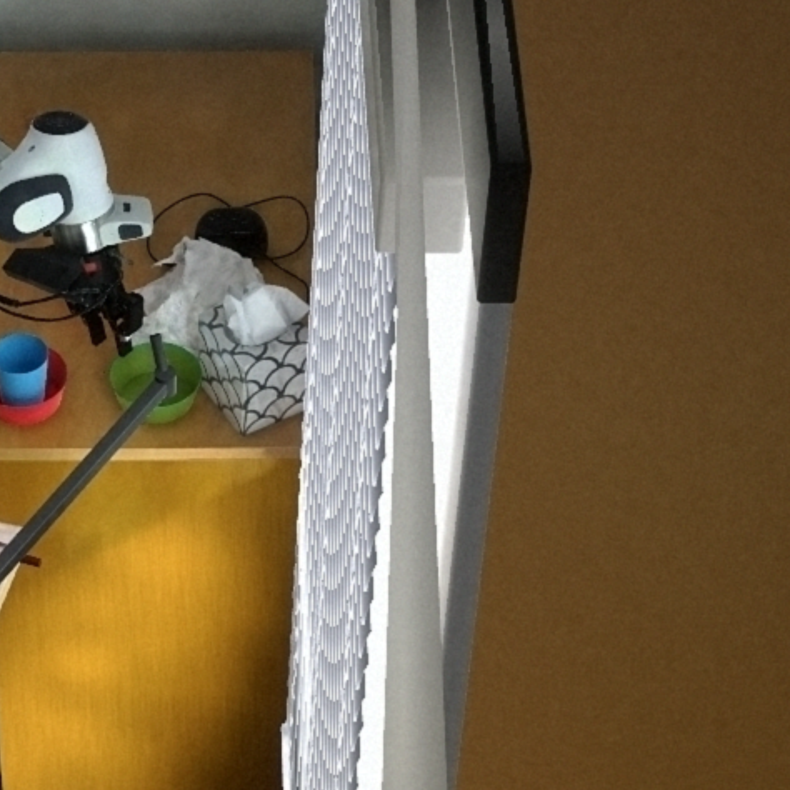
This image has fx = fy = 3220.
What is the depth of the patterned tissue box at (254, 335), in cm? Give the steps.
Real size ~ 20.2 cm
Edge pixels: (254, 282), (254, 432)
Apparent size = 432 - 282 = 150 px
Depth = focal length * real size / apparent size = 3220 * 20.2 / 150 = 433.6 cm
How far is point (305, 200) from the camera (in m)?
4.505
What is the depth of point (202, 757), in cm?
461.4
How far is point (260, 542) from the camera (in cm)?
430.5
